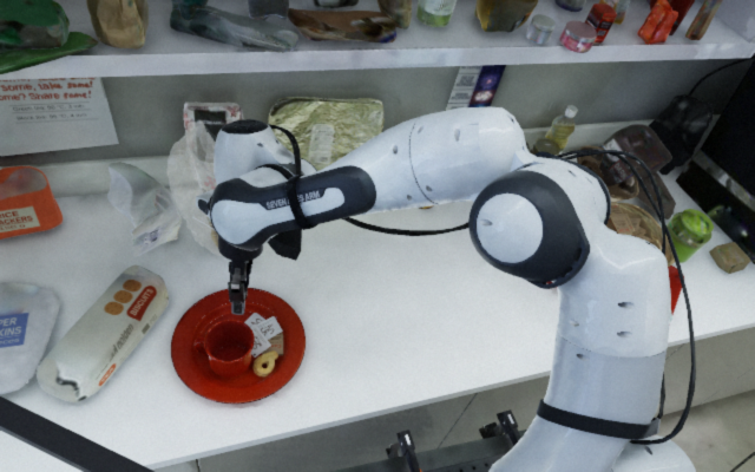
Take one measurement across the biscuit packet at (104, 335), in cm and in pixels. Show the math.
True span ≈ 11.1 cm
Edges: (82, 316), (128, 356)
Apparent span = √((128 − 82)² + (356 − 316)²) = 61 px
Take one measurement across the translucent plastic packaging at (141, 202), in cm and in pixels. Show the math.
True span ≈ 19.1 cm
Edges: (124, 162), (160, 244)
Apparent span = √((160 − 124)² + (244 − 162)²) = 90 px
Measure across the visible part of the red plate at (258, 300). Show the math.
True span ≈ 25.8 cm
Edges: (171, 345), (305, 345)
Apparent span = 305 − 171 = 134 px
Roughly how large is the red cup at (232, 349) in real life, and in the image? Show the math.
True span ≈ 10.5 cm
Edges: (212, 325), (247, 367)
Apparent span = √((247 − 212)² + (367 − 325)²) = 55 px
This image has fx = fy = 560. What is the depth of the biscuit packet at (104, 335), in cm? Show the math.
Distance = focal length × true span / apparent span = 560 × 11.1 / 61 = 101.9 cm
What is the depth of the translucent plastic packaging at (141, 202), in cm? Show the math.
Distance = focal length × true span / apparent span = 560 × 19.1 / 90 = 118.8 cm
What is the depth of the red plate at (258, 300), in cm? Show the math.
Distance = focal length × true span / apparent span = 560 × 25.8 / 134 = 107.8 cm
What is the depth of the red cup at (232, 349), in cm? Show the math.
Distance = focal length × true span / apparent span = 560 × 10.5 / 55 = 106.9 cm
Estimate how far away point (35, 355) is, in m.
1.01
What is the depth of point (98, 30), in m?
0.85
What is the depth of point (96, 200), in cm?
129.9
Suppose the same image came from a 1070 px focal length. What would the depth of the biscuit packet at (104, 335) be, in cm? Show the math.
Distance = focal length × true span / apparent span = 1070 × 11.1 / 61 = 194.7 cm
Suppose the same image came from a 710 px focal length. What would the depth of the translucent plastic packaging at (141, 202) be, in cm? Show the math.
Distance = focal length × true span / apparent span = 710 × 19.1 / 90 = 150.7 cm
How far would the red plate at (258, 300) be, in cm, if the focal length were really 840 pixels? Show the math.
Distance = focal length × true span / apparent span = 840 × 25.8 / 134 = 161.7 cm
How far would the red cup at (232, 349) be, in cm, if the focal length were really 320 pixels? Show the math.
Distance = focal length × true span / apparent span = 320 × 10.5 / 55 = 61.1 cm
